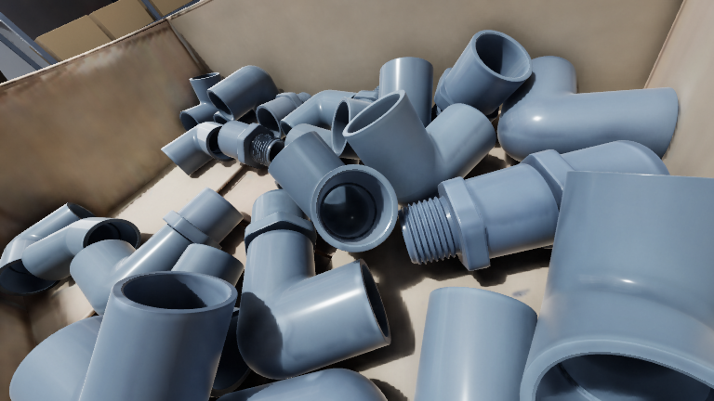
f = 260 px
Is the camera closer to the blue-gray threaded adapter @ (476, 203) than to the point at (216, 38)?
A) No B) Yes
B

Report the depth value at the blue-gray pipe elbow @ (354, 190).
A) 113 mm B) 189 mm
A

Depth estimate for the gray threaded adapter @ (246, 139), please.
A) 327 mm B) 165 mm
B

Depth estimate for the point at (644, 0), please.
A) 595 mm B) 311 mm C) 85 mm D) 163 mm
C

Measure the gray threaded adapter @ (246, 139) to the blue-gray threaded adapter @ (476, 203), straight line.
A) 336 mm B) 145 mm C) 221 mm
B

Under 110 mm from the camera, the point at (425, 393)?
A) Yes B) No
A

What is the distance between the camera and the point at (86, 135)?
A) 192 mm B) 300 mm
A

